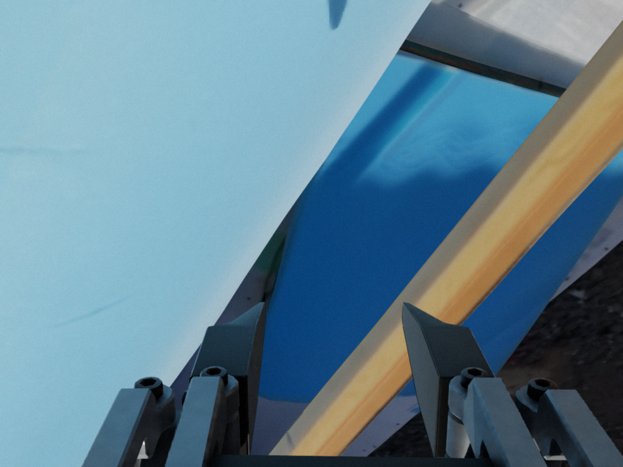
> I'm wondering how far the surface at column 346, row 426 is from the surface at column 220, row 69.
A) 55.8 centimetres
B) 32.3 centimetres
B
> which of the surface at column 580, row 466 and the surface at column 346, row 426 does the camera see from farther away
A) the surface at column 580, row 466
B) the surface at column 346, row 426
B
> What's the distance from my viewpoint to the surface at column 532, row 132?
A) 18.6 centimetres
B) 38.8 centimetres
B
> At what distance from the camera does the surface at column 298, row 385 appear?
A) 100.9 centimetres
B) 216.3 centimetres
A
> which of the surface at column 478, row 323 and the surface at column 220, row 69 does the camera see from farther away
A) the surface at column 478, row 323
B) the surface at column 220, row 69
A
